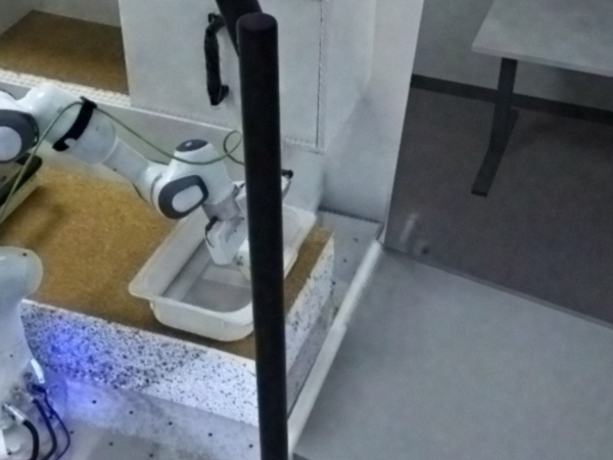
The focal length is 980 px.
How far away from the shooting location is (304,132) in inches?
89.64

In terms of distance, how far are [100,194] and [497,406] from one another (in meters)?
1.134

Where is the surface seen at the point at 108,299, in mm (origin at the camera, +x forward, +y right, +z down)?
(2234, -450, 158)

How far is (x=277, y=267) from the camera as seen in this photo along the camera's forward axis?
2.025 ft

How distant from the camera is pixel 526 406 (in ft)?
7.311

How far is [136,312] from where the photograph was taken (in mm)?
2199

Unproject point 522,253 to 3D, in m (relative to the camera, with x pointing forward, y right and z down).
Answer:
(3.897, 0.868, 0.093)

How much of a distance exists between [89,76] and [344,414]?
108.0cm

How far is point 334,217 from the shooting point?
9.096ft

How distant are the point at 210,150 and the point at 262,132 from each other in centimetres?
156.2

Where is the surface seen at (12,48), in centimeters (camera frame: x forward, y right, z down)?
(263.0, -77.4, -47.6)

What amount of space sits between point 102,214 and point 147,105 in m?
0.302

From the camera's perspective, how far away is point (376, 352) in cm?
236.6

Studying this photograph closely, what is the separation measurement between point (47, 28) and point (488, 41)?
68.91 inches

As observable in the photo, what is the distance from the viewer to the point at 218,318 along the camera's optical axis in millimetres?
2043

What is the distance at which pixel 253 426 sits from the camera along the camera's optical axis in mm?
2182

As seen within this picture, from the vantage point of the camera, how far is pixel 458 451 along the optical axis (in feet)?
6.983
